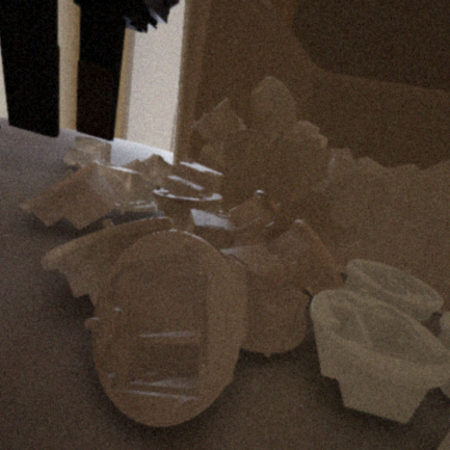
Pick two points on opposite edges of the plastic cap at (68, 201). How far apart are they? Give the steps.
Physical size: about 1.7 cm
Endpoints: (58, 183), (84, 226)
Size in pixels = sqrt((84 - 58)^2 + (226 - 183)^2) = 50 px
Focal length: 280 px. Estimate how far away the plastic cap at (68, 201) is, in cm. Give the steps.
Depth = focal length * physical size / size in pixels = 280 * 1.7 / 50 = 9.5 cm
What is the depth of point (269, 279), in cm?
6.8
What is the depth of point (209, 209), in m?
0.123
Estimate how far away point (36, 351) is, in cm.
5.3
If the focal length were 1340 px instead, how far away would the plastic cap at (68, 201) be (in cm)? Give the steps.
Depth = focal length * physical size / size in pixels = 1340 * 1.7 / 50 = 45.6 cm
